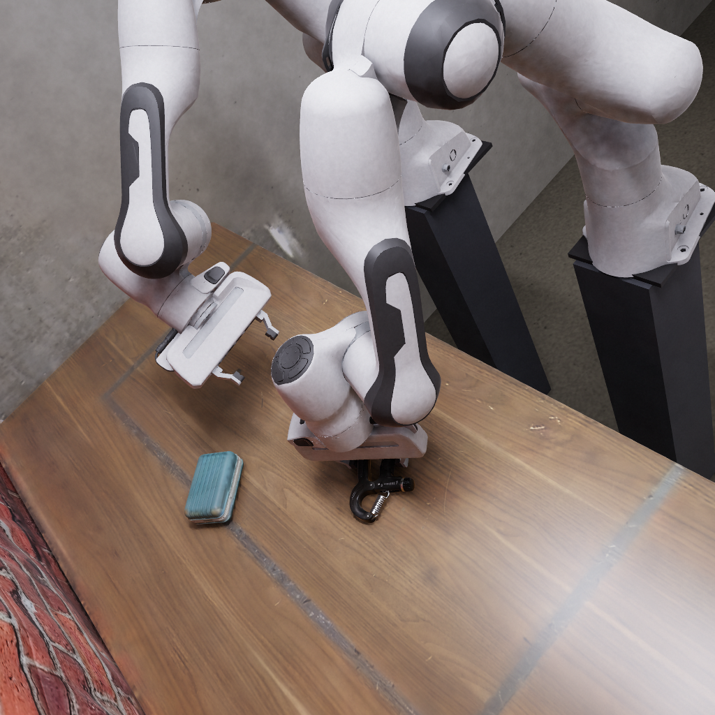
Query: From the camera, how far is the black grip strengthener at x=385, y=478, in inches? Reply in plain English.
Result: Looking through the camera, the black grip strengthener at x=385, y=478 is about 41.0 inches away.
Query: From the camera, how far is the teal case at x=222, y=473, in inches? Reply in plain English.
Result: Looking through the camera, the teal case at x=222, y=473 is about 45.3 inches away.
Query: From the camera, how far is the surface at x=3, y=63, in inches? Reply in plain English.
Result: Looking through the camera, the surface at x=3, y=63 is about 52.5 inches away.
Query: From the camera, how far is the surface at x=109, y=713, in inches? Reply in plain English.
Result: Looking through the camera, the surface at x=109, y=713 is about 34.6 inches away.
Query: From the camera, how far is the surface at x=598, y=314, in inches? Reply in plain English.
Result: Looking through the camera, the surface at x=598, y=314 is about 48.6 inches away.
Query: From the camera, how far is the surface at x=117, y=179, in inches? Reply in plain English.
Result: Looking through the camera, the surface at x=117, y=179 is about 61.3 inches away.
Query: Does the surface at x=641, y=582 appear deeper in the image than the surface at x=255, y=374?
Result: no
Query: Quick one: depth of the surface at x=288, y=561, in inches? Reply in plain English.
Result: Looking through the camera, the surface at x=288, y=561 is about 41.4 inches away.
